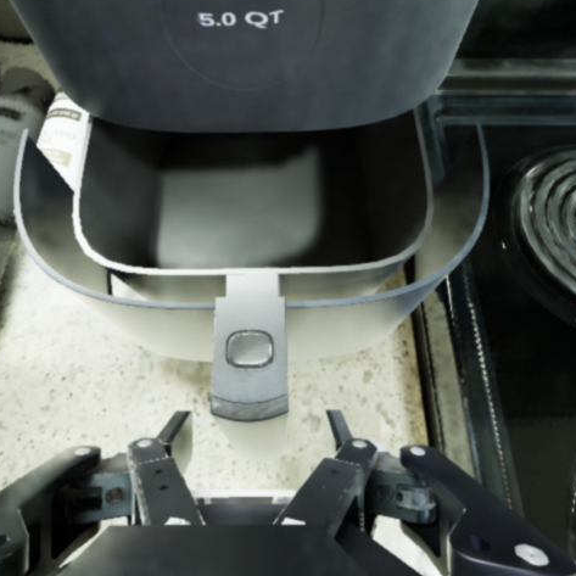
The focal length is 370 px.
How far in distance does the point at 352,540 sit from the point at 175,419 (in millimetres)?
96

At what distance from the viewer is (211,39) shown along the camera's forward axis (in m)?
0.156

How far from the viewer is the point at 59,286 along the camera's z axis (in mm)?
335

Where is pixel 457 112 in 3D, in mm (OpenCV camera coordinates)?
(155, -167, 347)

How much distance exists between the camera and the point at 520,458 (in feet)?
0.833

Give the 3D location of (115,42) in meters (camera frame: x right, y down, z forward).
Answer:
(-0.077, -0.110, 0.157)

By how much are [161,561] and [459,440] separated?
0.259m

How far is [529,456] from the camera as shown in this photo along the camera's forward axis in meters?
0.255

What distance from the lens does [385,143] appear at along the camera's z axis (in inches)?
11.08

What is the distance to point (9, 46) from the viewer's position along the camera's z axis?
30.7cm

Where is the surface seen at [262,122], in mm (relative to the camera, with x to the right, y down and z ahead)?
(-15, -92, 200)

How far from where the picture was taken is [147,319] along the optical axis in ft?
0.637

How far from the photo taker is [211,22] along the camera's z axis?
0.149 m

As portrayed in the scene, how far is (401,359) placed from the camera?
0.323 m
